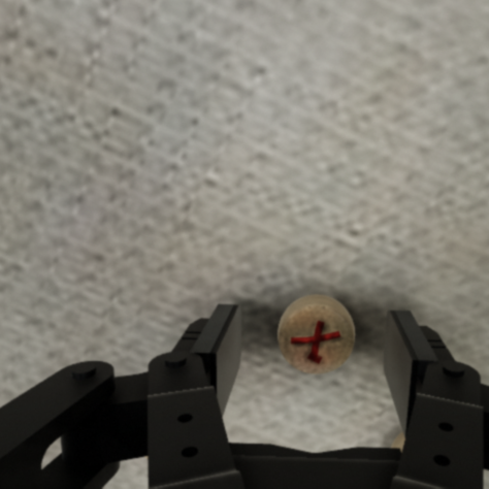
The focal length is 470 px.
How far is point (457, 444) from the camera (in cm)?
7.6
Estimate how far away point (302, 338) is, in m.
0.151
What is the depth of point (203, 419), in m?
0.080
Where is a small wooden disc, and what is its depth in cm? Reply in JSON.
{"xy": [316, 337], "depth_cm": 15.1}
